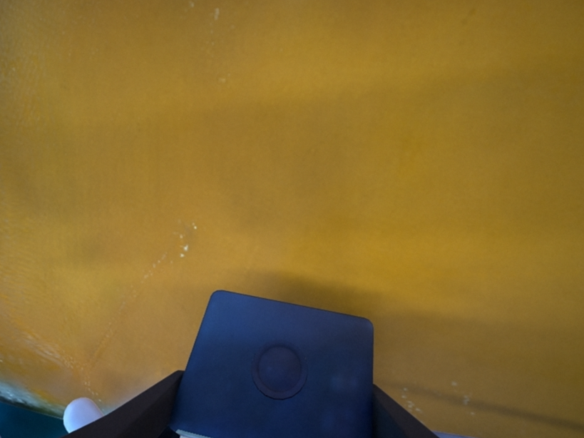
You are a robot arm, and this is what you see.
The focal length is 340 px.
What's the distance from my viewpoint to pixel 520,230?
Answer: 5 inches
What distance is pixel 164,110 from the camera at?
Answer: 6 inches
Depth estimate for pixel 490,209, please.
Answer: 5 inches
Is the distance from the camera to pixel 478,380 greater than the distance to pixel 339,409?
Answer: Yes
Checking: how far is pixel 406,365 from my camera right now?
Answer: 6 inches
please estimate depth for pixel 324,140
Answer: 5 inches
